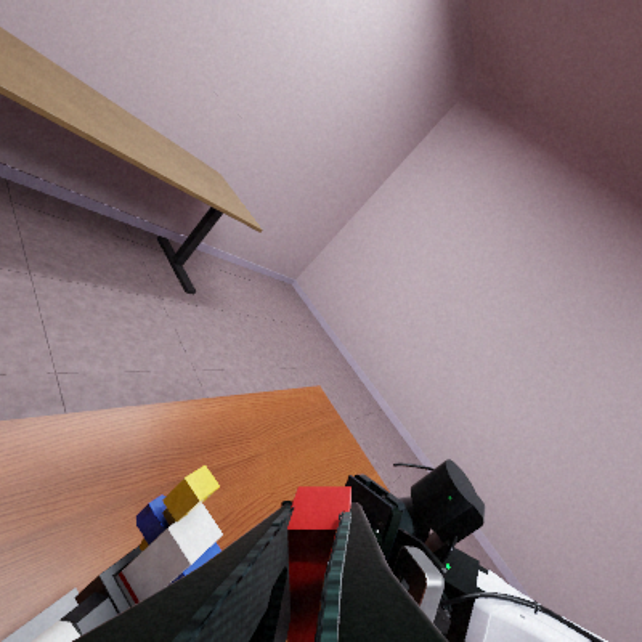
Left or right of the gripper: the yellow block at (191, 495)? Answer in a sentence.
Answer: I'd say left.
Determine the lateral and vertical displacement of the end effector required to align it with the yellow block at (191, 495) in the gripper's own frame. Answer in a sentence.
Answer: It's 0.088 metres left and 0.054 metres down.
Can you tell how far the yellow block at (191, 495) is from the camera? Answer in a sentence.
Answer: It's 0.170 metres away.
